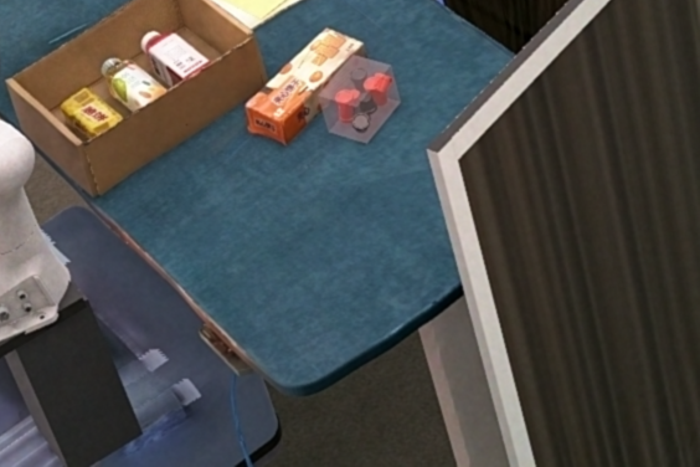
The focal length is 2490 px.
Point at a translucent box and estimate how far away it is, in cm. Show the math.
Location: (350, 92)
Endpoints: (331, 132), (387, 64)
Apparent span = √((387 − 331)² + (132 − 64)²) = 88 px
Actual span ≈ 14.9 cm
Depth = focal length × actual span ÷ apparent span = 2490 × 14.9 ÷ 88 = 421.6 cm
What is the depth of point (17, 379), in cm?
417.9
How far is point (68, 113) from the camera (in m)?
4.296
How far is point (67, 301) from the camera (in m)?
3.991
